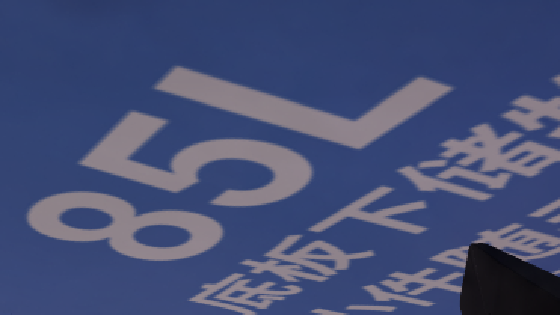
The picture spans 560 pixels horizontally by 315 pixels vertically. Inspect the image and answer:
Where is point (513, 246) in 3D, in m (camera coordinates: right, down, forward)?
(0.068, 0.026, 0.292)

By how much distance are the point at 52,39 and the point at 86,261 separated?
123mm

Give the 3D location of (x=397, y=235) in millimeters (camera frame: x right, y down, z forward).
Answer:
(33, 23, 283)

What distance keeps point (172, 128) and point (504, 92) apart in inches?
2.90

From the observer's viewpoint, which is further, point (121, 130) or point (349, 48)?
point (121, 130)

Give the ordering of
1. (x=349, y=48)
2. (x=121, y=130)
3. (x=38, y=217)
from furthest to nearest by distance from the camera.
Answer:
(x=38, y=217) > (x=121, y=130) > (x=349, y=48)

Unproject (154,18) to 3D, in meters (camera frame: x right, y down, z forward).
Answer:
(-0.024, -0.027, 0.185)

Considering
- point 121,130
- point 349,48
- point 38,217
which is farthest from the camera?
point 38,217

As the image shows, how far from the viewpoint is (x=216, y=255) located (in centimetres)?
29.5

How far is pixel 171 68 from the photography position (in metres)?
0.201

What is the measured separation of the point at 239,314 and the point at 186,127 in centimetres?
13.7

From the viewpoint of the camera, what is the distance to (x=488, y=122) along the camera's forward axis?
225 millimetres

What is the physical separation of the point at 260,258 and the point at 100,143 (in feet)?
0.277

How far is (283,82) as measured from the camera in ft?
0.680

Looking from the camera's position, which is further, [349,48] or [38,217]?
[38,217]

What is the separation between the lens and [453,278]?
31.5cm

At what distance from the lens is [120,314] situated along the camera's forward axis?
0.345 meters

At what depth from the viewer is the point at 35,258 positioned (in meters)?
0.296

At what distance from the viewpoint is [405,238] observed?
0.285 m

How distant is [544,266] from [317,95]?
0.127m

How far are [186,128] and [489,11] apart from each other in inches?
2.93

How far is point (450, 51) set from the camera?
19.9 centimetres
